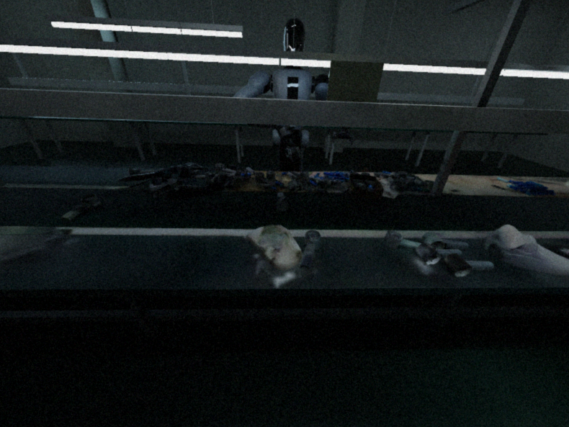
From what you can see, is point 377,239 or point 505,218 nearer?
point 377,239

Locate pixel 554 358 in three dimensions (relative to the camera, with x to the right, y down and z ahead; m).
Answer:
(1.430, 0.751, 1.136)

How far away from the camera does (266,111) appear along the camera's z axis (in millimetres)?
914

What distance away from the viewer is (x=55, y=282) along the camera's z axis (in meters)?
0.653

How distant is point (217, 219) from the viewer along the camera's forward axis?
0.951 meters

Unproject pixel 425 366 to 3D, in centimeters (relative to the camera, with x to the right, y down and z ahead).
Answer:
(71.1, 75.3, 110.6)

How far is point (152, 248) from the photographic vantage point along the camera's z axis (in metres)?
0.781

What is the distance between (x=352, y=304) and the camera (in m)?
1.390

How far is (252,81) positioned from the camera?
1.319 metres

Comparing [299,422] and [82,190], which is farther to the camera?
[82,190]

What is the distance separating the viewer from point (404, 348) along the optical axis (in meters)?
1.175

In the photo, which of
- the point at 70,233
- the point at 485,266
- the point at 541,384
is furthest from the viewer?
the point at 541,384

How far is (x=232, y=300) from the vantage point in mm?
1409

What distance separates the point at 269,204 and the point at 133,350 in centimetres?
101.8

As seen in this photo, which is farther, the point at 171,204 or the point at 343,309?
the point at 343,309

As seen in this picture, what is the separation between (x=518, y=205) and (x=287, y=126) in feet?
4.436

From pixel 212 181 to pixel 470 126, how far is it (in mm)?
1353

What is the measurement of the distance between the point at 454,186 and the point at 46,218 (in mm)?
2126

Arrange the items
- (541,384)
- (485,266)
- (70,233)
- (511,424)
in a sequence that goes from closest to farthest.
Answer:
(485,266), (70,233), (511,424), (541,384)

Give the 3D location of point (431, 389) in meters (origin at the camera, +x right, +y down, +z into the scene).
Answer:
(0.687, 0.802, 1.029)

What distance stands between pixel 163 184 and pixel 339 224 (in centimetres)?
95.9

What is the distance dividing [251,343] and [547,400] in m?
1.397

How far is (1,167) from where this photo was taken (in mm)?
1398
